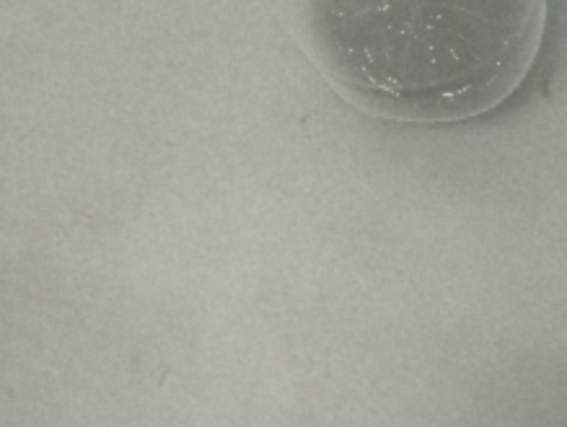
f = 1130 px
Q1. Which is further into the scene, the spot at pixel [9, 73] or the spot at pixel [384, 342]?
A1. spot at pixel [9, 73]

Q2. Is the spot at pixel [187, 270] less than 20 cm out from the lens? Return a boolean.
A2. false

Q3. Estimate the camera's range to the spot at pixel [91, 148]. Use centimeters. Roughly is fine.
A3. 29

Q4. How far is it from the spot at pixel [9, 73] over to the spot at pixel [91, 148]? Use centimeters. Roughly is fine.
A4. 3

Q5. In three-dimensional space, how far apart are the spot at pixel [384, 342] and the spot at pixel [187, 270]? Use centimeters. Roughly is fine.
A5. 5

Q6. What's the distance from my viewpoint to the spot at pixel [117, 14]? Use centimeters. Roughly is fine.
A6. 30

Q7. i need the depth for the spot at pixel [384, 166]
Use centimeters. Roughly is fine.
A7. 27

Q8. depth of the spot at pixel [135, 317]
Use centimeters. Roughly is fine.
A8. 28

